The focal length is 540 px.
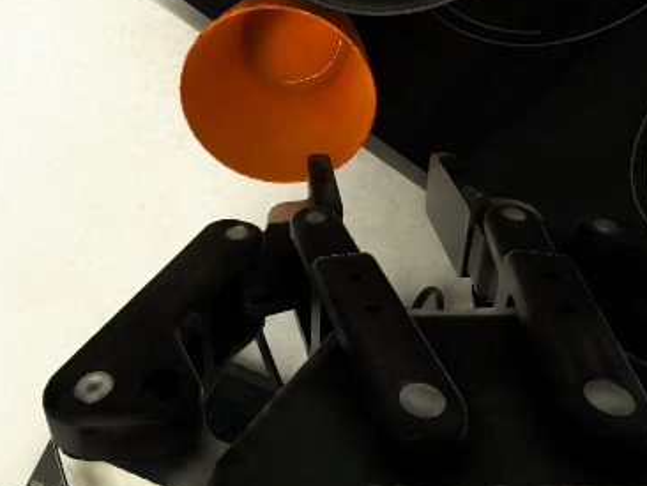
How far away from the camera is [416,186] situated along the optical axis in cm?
33.0

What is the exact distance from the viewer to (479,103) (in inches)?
11.21

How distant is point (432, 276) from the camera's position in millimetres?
379

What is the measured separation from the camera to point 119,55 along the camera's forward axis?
0.927 feet

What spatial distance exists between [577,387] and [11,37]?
31.9 cm

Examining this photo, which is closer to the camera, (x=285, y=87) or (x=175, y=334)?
(x=175, y=334)

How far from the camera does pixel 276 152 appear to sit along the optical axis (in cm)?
24.3

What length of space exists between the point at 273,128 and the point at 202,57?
51mm

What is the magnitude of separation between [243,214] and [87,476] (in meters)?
0.28

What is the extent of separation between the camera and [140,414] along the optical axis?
7.9 cm

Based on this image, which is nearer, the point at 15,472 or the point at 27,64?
the point at 27,64

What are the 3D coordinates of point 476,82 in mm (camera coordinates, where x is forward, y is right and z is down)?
(277, 77, -83)

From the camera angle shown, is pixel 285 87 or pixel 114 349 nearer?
pixel 114 349

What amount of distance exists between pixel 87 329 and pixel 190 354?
388 mm

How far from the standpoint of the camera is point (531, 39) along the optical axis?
26.0cm

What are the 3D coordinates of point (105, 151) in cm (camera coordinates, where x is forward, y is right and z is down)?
(32.8, -13.9, -5.9)

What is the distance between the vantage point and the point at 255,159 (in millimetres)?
237
